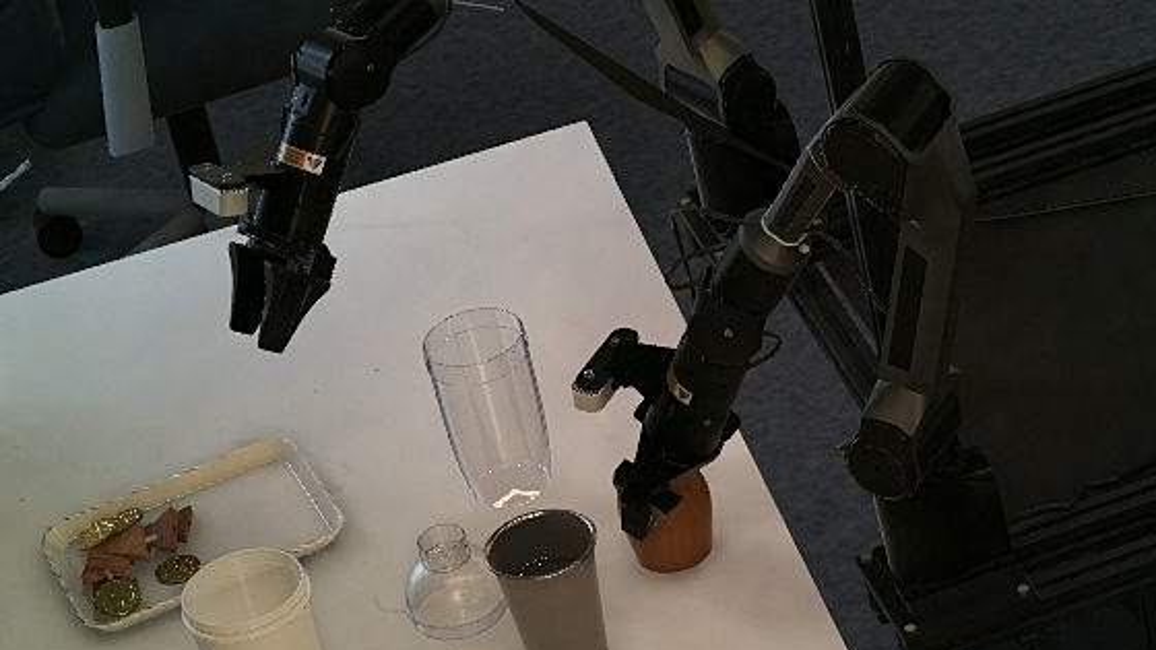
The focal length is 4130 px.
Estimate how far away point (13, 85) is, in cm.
474.3
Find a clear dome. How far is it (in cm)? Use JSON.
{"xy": [434, 595], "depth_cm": 331.6}
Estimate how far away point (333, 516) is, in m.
3.488
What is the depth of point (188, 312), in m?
3.826
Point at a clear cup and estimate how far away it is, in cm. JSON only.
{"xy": [461, 368], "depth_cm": 337.3}
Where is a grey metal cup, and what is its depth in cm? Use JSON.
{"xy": [543, 576], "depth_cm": 316.6}
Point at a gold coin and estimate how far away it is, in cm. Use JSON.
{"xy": [116, 599], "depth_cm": 345.2}
